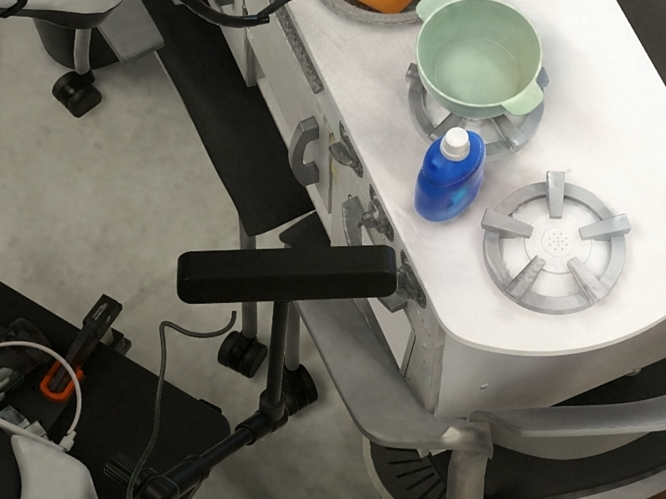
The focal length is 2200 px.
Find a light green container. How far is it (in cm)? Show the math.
Location: (480, 79)
Edge pixels: (415, 54), (542, 54)
Apparent size = 542 - 415 = 127 px
Actual size ≈ 11.9 cm
Distance = focal length · actual size / apparent size = 2200 · 11.9 / 127 = 206.1 cm
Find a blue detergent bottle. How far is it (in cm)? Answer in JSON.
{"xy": [451, 178], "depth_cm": 196.4}
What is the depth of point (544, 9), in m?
2.170
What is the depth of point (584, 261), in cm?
201.7
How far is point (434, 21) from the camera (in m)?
2.072
